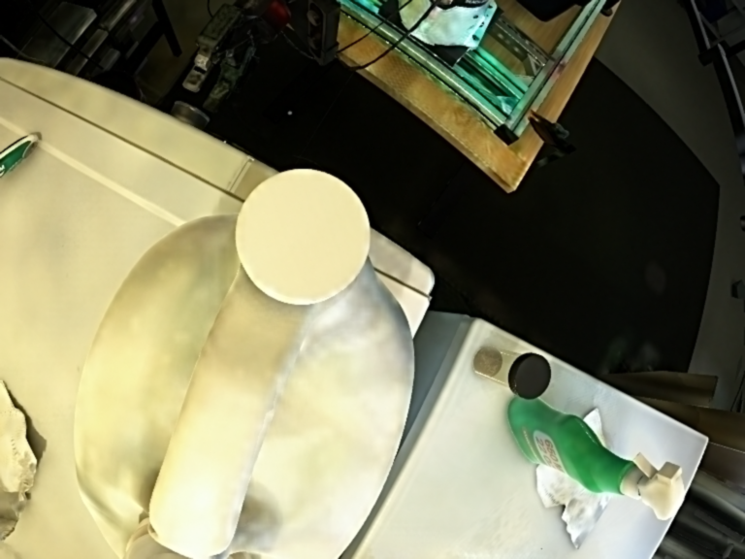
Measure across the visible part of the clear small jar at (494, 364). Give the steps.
Real span ≈ 4.0 cm
Opposite edges: (489, 380), (500, 348)
Span in pixels = √((500 - 489)² + (380 - 348)²) = 34 px
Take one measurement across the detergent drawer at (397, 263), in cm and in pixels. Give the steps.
Real span ≈ 2.8 cm
Opposite edges: (391, 274), (406, 250)
Span in pixels = √((406 - 391)² + (274 - 250)²) = 28 px
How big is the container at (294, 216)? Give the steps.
Real span ≈ 3.3 cm
Opposite edges: (255, 283), (350, 188)
Span in pixels = √((350 - 255)² + (283 - 188)²) = 134 px
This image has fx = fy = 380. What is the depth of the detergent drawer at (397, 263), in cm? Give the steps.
Distance from the camera = focal length · real span / span in pixels = 380 · 2.8 / 28 = 38.0 cm
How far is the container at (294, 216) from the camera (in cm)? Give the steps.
Distance from the camera = focal length · real span / span in pixels = 380 · 3.3 / 134 = 9.4 cm
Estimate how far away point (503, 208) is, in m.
1.514
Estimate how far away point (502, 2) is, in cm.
67.3
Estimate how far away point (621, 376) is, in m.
1.105
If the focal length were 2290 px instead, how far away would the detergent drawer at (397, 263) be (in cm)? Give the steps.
Distance from the camera = focal length · real span / span in pixels = 2290 · 2.8 / 28 = 229.0 cm
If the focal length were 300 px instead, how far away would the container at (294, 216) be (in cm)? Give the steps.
Distance from the camera = focal length · real span / span in pixels = 300 · 3.3 / 134 = 7.4 cm
